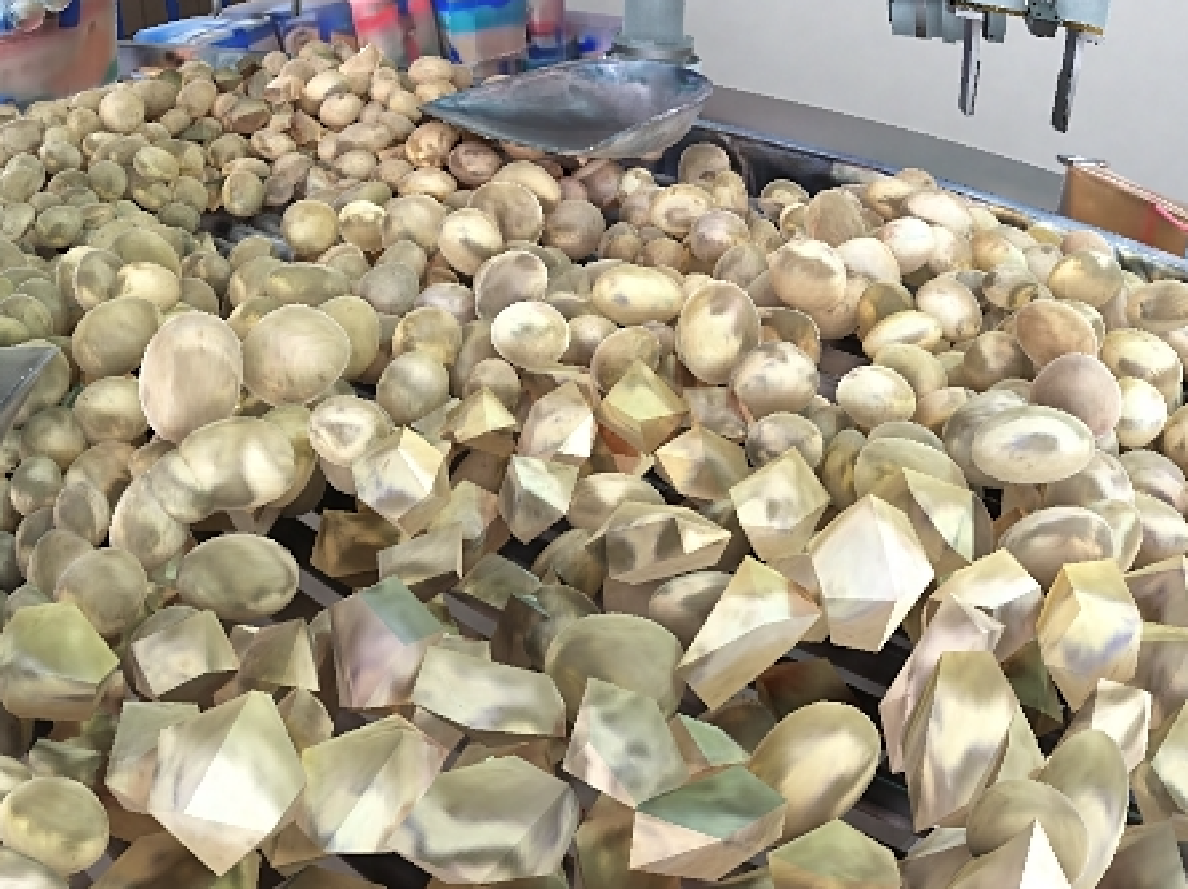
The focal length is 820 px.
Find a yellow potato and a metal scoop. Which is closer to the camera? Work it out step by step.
Yellow potato: at (700, 335), depth: about 39.4 cm
Metal scoop: at (599, 124), depth: about 77.1 cm
Comparison: 39.4 < 77.1
Answer: yellow potato
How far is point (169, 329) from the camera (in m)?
0.342
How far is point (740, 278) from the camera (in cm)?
48.7
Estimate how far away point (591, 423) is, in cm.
35.1
